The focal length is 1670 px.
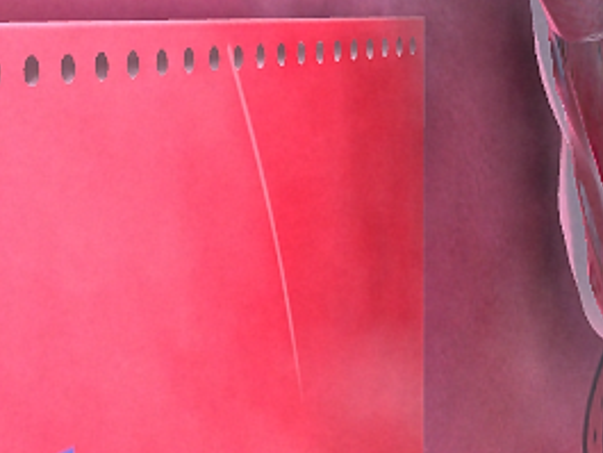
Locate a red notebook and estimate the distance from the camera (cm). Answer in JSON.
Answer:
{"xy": [178, 253], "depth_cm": 16.5}

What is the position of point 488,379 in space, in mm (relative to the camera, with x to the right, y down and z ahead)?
(31, 26, 282)

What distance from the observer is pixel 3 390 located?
5.30 inches

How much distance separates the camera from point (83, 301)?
147mm

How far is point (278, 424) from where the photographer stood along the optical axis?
19.2cm

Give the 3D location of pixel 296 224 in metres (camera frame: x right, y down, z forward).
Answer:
(-0.001, 0.000, 0.195)

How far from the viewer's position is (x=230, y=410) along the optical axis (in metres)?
0.179

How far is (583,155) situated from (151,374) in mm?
132

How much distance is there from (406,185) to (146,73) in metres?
0.083

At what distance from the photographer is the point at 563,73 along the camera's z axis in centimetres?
26.6

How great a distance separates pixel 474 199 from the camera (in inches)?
10.75

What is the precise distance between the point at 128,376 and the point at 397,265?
0.082 meters

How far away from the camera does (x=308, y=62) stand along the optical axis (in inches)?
7.74

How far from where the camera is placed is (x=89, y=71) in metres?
0.146
